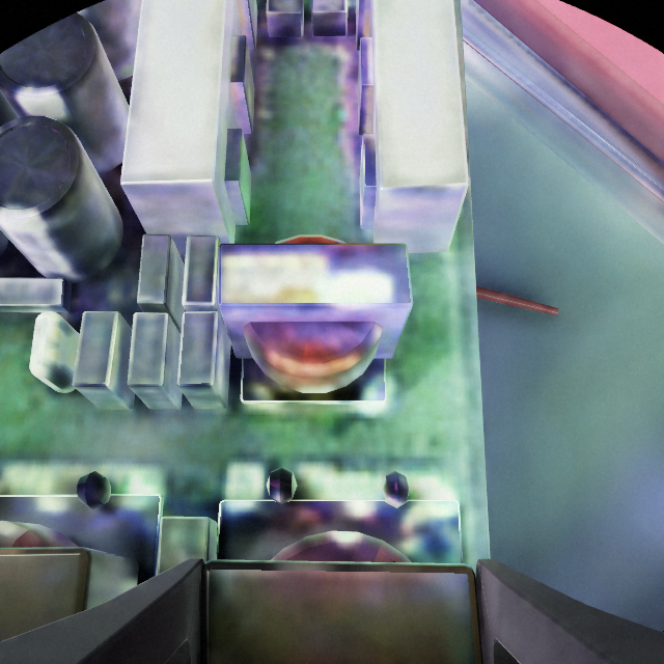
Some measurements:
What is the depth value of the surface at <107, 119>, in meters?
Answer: The surface at <107, 119> sits about 0.177 m away.
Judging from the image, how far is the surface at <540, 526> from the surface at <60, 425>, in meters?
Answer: I'd say 0.153 m.
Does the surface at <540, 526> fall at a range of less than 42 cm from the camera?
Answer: Yep.
